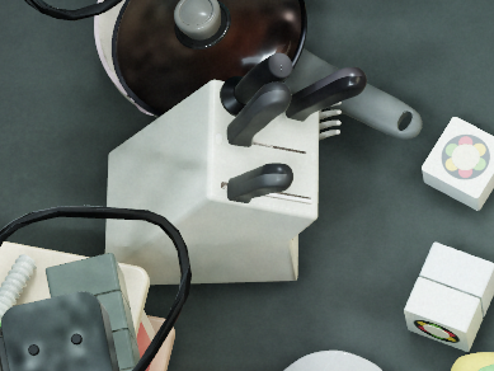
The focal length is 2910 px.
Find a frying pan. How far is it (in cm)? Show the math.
Position in the image: (393, 113)
Endpoints: (370, 126), (386, 92)
Span in the image = sqrt((386 - 370)**2 + (126 - 92)**2) = 38 px
True span ~ 2.1 cm
Depth = focal length * true span / span in the image = 2910 * 2.1 / 38 = 160.8 cm
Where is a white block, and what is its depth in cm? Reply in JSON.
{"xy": [438, 318], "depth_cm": 161.1}
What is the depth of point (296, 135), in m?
1.576
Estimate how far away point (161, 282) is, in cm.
167.0
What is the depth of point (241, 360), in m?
1.661
